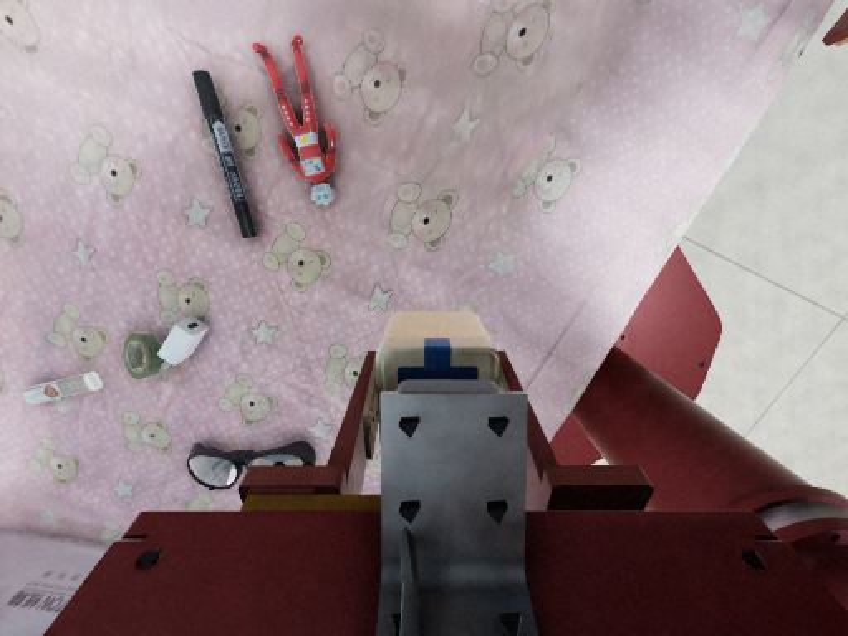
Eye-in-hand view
<question>Looking at the gripper, is the green tape roll near (136,368) off to its left or its right?</question>
<answer>left</answer>
<question>Looking at the gripper, is the white charger near (179,340) off to its left or its right?</question>
<answer>left</answer>
<question>Looking at the gripper, is the black glasses near (209,474) off to its left or its right?</question>
<answer>left</answer>
<question>Looking at the gripper, is the black marker pen near (237,192) off to its left or its right?</question>
<answer>left</answer>
<question>Looking at the gripper, is the square tin near (408,322) off to its left or its right?</question>
<answer>left</answer>
<question>Would a 100 millimeters advance of the TCP along its approach vector fall short of the black glasses near (209,474)? Answer yes or no.</question>
<answer>yes</answer>
<question>Still short of the white charger near (179,340) after the jaws advance 100 millimeters straight ahead? Answer yes or no.</question>
<answer>yes</answer>
